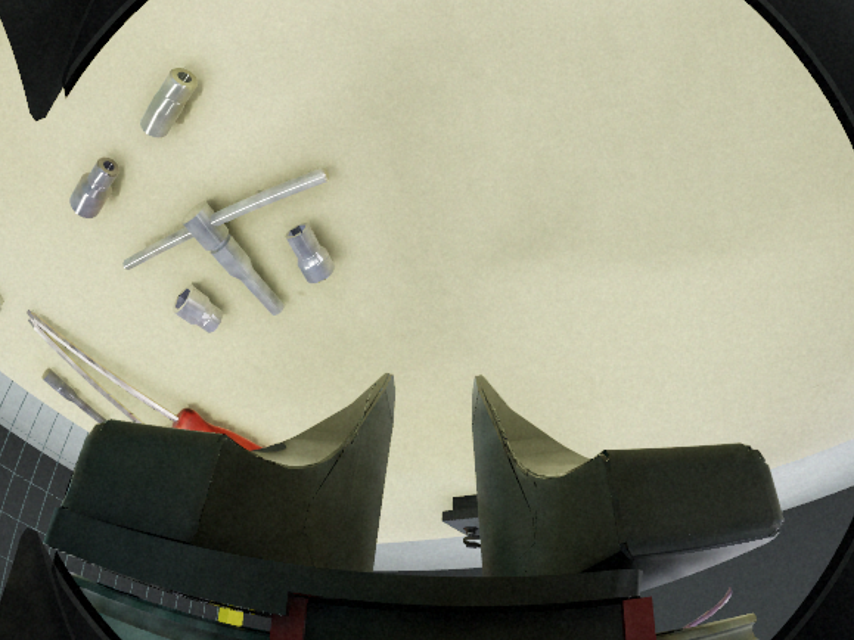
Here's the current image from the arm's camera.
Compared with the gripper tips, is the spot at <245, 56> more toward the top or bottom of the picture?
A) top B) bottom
A
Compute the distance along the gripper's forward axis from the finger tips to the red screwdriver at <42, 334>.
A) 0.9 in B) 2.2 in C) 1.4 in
B
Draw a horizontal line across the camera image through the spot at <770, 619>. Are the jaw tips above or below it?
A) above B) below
A
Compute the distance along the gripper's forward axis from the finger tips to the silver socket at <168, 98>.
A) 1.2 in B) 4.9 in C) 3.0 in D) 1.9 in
D
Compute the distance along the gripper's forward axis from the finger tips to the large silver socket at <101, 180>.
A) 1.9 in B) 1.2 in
A
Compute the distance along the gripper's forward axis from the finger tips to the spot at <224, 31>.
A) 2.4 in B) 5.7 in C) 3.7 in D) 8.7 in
A
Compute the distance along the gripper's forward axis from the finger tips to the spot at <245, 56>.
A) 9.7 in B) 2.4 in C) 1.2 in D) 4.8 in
B
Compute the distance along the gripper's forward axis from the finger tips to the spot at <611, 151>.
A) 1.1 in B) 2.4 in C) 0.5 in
B
